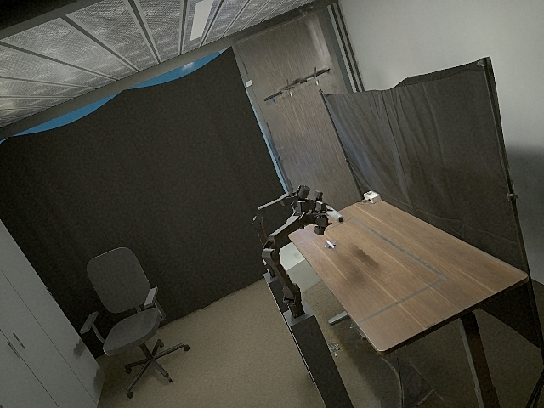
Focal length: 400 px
<question>The spot at (x=394, y=45) — depth?
a: 3.25 m
b: 1.93 m</question>
<answer>a: 3.25 m</answer>
<question>Report the depth value at the spot at (x=522, y=129).
a: 4.40 m
b: 2.37 m</question>
<answer>b: 2.37 m</answer>
<question>How far into the scene is the spot at (x=439, y=76), counting from the camera?
a: 1.81 m
b: 2.98 m
c: 0.66 m
d: 1.09 m</question>
<answer>a: 1.81 m</answer>
<question>Compare the spot at (x=306, y=377) with the spot at (x=524, y=19): which one is closer to the camera?
a: the spot at (x=306, y=377)
b: the spot at (x=524, y=19)</question>
<answer>b: the spot at (x=524, y=19)</answer>
